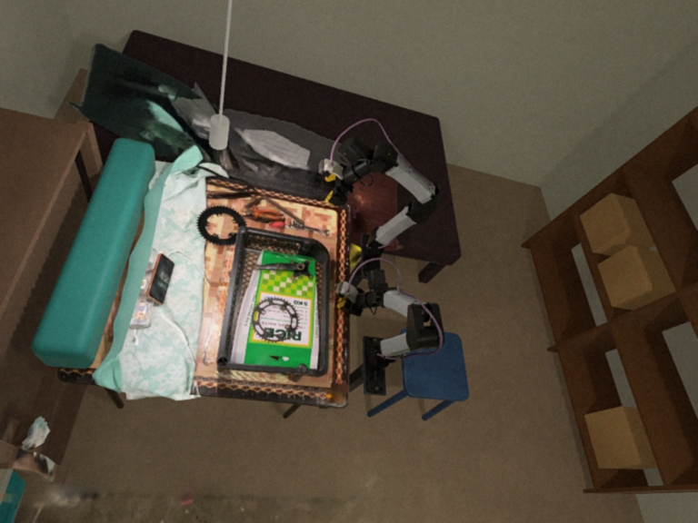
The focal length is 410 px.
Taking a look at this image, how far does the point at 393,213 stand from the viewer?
6.886ft

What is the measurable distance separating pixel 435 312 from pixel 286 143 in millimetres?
1263

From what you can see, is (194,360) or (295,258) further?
(295,258)

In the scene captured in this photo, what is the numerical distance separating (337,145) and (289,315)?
1137mm

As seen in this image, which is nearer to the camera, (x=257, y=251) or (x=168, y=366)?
(x=168, y=366)

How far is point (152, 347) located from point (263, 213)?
63.7cm

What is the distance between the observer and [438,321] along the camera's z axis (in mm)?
1170

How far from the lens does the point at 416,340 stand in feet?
3.718

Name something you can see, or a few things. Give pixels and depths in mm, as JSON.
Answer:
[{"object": "phone", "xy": [163, 262], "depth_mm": 1377}, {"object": "pale green tablecloth", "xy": [164, 347], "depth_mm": 1284}, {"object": "black plastic crate", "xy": [324, 258], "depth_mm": 1594}, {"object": "green rice sack", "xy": [294, 289], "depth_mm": 1529}, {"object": "black chainring", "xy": [233, 239], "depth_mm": 1553}, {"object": "grey chainring", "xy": [253, 322], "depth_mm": 1410}]

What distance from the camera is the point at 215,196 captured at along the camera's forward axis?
5.292ft

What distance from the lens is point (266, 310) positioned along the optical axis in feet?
4.767

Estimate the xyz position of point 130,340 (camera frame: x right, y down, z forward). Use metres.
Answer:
(-0.662, 0.241, 1.250)

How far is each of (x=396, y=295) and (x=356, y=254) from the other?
85.2cm

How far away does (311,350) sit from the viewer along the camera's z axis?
141.9cm

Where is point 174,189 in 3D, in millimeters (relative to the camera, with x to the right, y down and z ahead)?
(-644, -267, 1528)

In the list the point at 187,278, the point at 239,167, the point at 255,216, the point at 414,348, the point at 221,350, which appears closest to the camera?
the point at 414,348

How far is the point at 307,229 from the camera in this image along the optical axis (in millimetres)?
1683

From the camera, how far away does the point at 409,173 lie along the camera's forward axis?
1298 mm
